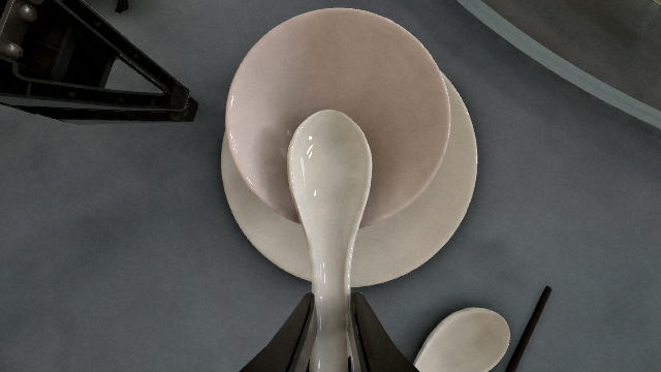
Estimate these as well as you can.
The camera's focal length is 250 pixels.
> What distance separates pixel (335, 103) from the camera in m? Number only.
0.168
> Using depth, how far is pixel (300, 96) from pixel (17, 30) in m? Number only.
0.134
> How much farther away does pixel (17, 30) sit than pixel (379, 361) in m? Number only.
0.060
